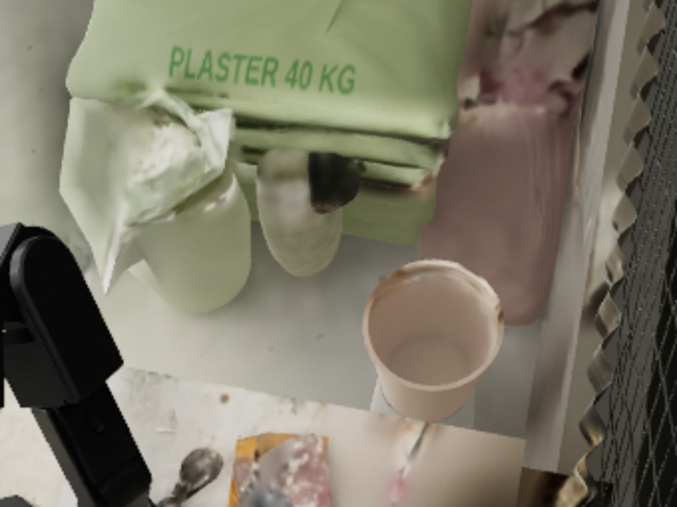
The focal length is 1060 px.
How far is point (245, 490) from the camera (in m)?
1.40
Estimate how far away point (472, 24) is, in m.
2.26
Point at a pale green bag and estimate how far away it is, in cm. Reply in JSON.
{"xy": [142, 173], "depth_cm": 192.5}
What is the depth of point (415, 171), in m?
1.97
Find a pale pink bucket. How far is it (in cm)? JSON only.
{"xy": [441, 340], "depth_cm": 194.1}
